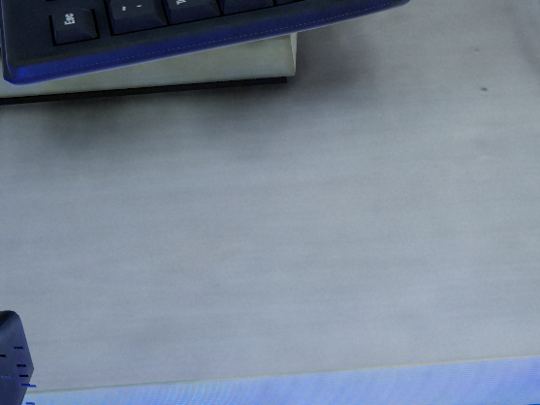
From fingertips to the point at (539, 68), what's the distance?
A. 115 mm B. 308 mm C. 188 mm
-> B.
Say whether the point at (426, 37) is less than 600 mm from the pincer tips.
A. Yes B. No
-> A.
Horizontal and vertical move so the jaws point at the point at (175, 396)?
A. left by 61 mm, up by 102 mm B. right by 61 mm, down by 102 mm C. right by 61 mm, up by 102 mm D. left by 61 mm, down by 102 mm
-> D.
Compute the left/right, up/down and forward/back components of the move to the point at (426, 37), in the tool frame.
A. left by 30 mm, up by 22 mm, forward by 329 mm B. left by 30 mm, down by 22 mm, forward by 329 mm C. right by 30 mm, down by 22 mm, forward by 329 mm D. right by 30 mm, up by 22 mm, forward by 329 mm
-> C.
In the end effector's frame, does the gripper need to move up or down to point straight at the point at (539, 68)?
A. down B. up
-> A.
